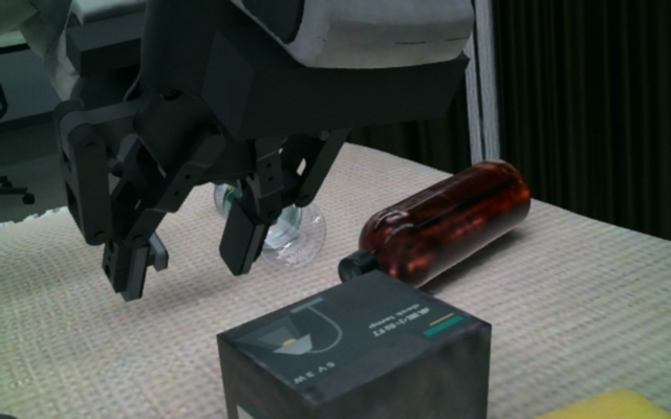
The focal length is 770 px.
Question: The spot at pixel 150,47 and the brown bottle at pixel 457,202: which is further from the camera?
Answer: The brown bottle at pixel 457,202

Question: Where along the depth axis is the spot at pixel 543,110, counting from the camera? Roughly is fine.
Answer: About 110 cm

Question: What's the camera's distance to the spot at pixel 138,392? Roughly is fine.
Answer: About 51 cm

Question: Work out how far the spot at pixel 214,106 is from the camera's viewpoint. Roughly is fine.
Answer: About 24 cm

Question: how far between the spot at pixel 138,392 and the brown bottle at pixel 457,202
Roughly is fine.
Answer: About 27 cm

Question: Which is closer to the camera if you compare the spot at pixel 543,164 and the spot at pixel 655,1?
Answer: The spot at pixel 655,1

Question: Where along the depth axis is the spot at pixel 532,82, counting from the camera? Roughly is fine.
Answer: About 111 cm

